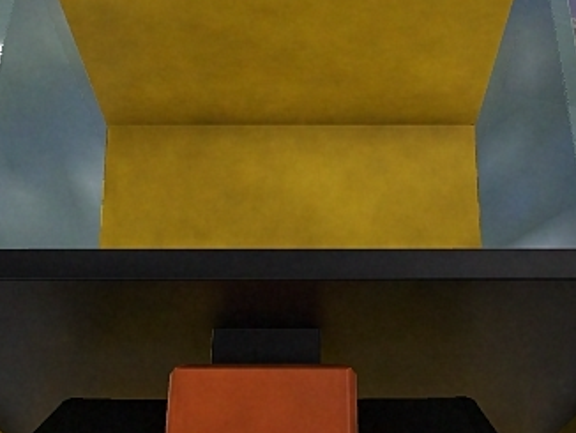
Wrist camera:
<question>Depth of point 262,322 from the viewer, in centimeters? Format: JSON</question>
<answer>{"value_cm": 7.7}</answer>
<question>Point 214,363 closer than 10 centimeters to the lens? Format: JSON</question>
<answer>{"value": true}</answer>
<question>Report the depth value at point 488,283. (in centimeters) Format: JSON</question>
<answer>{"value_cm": 6.8}</answer>
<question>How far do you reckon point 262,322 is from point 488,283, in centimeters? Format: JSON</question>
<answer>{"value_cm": 2.1}</answer>
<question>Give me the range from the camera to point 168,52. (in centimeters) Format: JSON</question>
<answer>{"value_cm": 15.2}</answer>
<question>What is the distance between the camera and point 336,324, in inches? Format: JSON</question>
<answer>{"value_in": 3.0}</answer>
